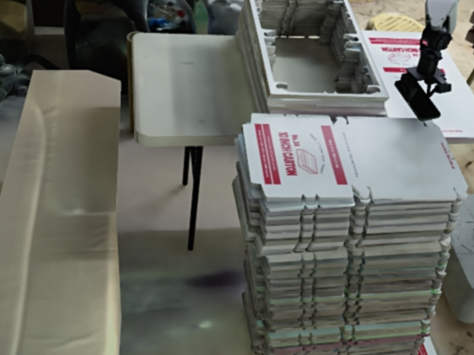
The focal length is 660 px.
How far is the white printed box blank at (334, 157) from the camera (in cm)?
197.0
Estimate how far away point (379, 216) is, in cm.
185.4
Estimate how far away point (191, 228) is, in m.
2.564
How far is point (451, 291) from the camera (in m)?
2.560
